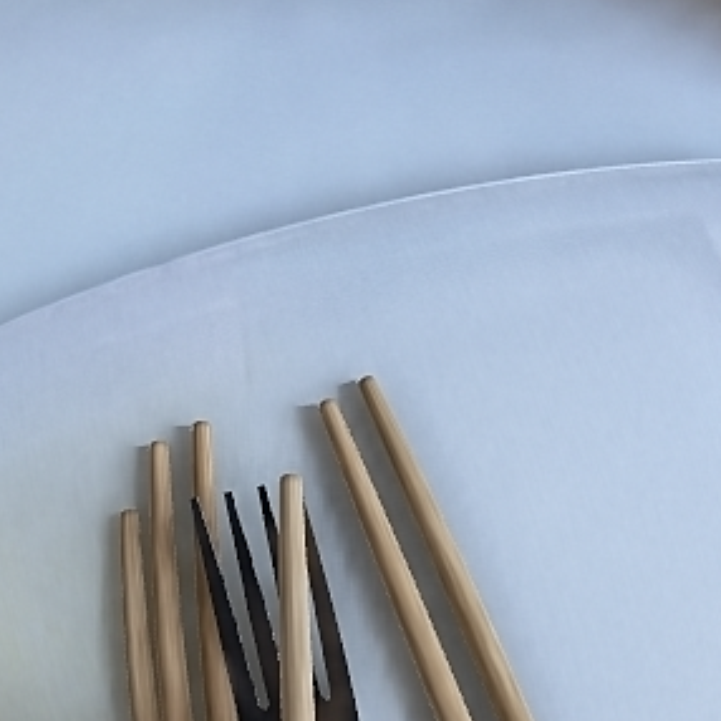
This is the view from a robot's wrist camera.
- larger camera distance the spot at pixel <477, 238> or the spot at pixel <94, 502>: The spot at pixel <477, 238>
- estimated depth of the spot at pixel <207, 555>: 9.5 centimeters
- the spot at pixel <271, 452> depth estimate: 11.3 centimeters
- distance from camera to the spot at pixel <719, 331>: 12.7 centimeters
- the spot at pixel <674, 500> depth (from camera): 11.3 centimeters
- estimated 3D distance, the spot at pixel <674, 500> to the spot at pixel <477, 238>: 7.2 centimeters
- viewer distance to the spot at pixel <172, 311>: 12.2 centimeters
